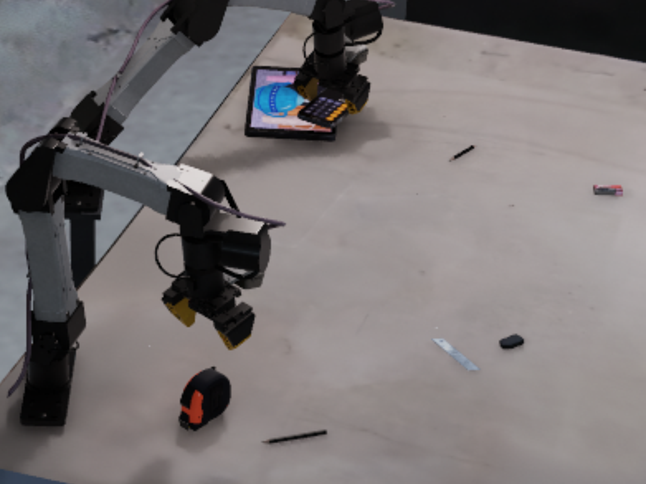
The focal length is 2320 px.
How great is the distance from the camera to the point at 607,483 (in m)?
3.49

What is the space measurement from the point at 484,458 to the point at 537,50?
135.6 centimetres

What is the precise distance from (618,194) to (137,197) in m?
1.17

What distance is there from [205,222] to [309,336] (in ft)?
1.67

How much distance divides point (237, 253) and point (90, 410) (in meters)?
0.41

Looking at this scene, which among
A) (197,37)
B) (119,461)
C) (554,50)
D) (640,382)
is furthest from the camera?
(554,50)

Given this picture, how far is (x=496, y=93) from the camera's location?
4.50 meters

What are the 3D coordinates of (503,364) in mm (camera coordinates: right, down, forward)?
(290, 197, 3738)

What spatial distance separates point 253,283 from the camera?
348.1cm

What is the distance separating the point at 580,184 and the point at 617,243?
203 mm

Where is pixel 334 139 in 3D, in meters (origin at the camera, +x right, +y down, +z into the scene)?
(0.021, -0.190, 4.314)

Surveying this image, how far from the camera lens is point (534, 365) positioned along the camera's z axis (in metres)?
3.74

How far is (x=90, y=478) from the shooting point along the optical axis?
3442 millimetres

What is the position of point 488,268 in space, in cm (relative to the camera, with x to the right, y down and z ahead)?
(28.3, 4.5, 397.6)

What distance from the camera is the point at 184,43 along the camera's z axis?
404.5cm

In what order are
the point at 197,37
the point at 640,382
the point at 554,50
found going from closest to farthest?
the point at 640,382 < the point at 197,37 < the point at 554,50

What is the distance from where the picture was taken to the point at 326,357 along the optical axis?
3.73 metres

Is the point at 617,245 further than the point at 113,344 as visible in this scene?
Yes

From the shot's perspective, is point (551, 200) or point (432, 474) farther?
point (551, 200)

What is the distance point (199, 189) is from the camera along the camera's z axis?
10.913 ft

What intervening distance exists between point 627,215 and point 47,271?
1.17 m

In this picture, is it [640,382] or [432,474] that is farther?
[640,382]

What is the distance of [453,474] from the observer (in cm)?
348.9
